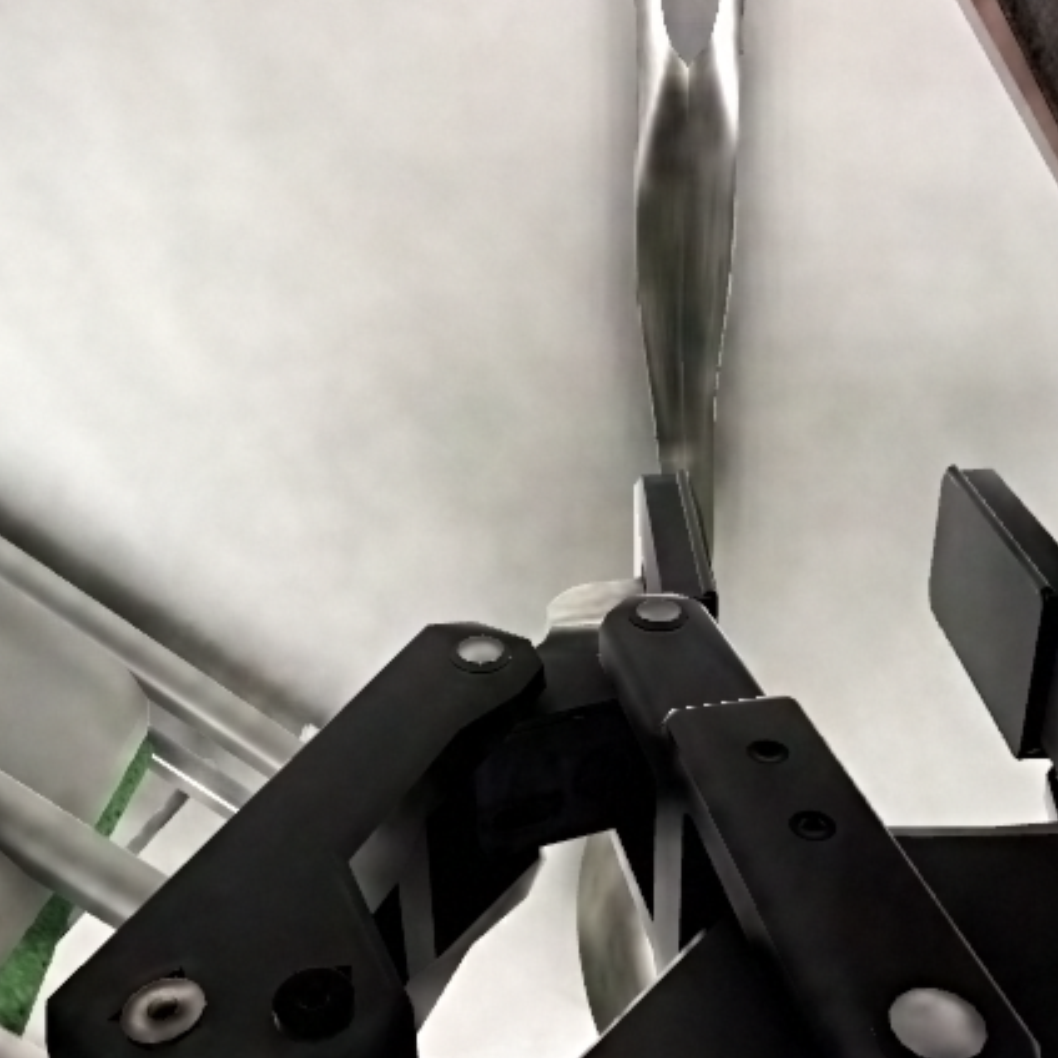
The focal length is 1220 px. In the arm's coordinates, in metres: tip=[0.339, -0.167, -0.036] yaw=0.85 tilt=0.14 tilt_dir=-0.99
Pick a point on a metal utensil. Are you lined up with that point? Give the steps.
Metal utensil: pixel (692, 200)
Going straight down, the gripper lands at: (759, 369)
Offset right in the picture ≈ -0.014 m
Offset up in the picture ≈ 0.032 m
Picture right, in the arm's axes = (cos(yaw), sin(yaw)) = (cos(0.85), sin(0.85)) = (0.660, 0.751)
Picture up, in the arm's axes = (-sin(yaw), cos(yaw)) = (-0.751, 0.660)
Move = offset right × picture right + offset up × picture up = -0.014 × (0.660, 0.751) + 0.032 × (-0.751, 0.660) = (-0.033, 0.011) m
Target = tip + move = (0.339, -0.167) + (-0.033, 0.011) = (0.306, -0.156) m
Distance to move = √((-0.033)² + 0.011²) = 0.035 m
Lined up (within 0.02 m)? 0.035 ≥ 0.02, so no
